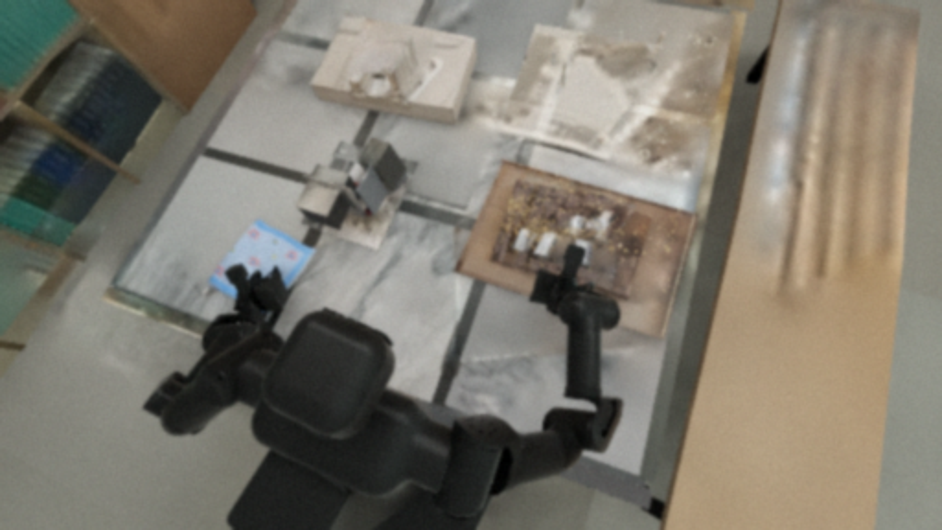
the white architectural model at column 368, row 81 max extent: 0.56 metres.
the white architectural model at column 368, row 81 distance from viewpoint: 1.60 metres.
